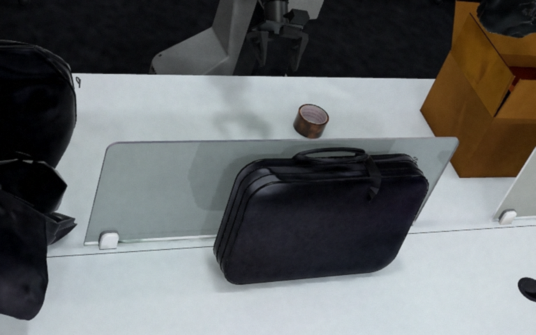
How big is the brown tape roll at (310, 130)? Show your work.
Actual size ≈ 8.4 cm
Opposite edges: (296, 115), (325, 127)
Size in the image = √((325 - 296)² + (127 - 115)²) = 31 px
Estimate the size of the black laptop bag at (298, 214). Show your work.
Actual size ≈ 45.4 cm
Opposite edges: (221, 222), (422, 203)
Size in the image = √((422 - 221)² + (222 - 203)²) = 202 px
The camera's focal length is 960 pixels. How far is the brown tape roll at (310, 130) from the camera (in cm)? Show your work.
Distance = focal length · actual size / size in the image = 960 · 8.4 / 31 = 260.1 cm
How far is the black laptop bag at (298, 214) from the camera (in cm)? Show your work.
Distance = focal length · actual size / size in the image = 960 · 45.4 / 202 = 215.8 cm
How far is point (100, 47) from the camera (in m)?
3.818
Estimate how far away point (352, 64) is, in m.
4.239
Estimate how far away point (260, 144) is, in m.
2.025
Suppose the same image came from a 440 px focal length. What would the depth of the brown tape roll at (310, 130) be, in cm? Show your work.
Distance = focal length · actual size / size in the image = 440 · 8.4 / 31 = 119.2 cm
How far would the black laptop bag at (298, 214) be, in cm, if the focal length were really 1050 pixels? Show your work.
Distance = focal length · actual size / size in the image = 1050 · 45.4 / 202 = 236.0 cm
